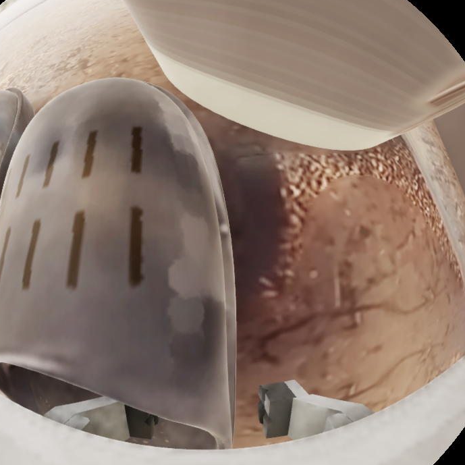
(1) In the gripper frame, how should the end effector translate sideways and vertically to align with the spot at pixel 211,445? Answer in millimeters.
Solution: You'd move 2 millimeters right and 32 millimeters down.
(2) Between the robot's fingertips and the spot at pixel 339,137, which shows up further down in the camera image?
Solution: The robot's fingertips are further down in the camera image.
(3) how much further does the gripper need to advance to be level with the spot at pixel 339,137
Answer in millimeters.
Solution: Roughly 5 millimeters ahead of the tips.
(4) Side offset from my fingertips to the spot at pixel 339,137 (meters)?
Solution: Estimate: 0.08 meters right.
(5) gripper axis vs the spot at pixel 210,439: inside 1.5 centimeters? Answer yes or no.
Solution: no
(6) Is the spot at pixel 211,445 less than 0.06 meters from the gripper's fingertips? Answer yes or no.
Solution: yes
